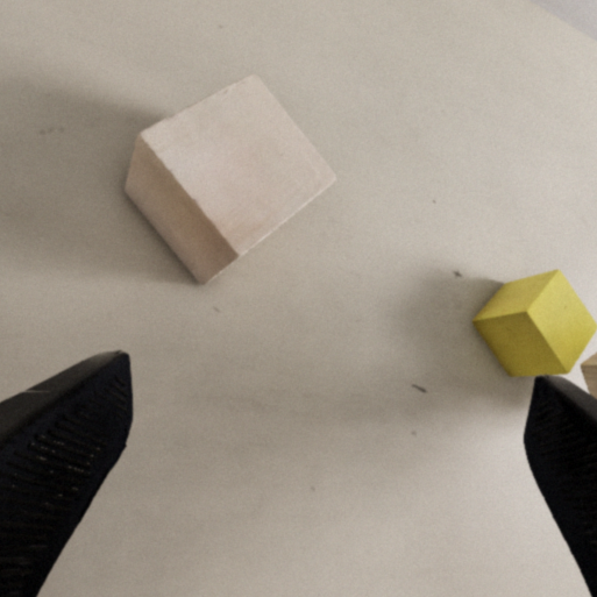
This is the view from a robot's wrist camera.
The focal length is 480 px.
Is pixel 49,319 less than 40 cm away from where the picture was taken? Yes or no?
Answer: yes
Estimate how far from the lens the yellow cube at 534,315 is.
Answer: 35.1 cm
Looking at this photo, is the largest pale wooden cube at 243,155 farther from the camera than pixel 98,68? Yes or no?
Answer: no
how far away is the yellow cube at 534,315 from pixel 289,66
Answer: 27.7 cm
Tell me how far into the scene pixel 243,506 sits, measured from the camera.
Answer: 31.0 cm
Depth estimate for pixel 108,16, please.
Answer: 32.5 cm
